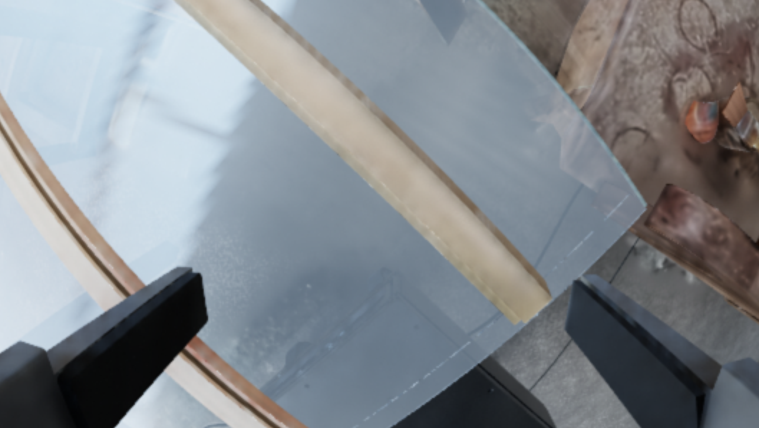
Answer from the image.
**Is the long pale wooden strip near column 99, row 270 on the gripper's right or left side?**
left

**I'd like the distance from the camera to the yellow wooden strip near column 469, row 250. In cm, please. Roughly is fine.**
10

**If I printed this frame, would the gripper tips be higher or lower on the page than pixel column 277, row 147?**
lower

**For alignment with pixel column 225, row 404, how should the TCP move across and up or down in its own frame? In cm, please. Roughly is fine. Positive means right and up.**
-5, -5

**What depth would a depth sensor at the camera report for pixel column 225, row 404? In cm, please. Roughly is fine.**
12

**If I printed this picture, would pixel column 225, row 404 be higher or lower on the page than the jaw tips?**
lower

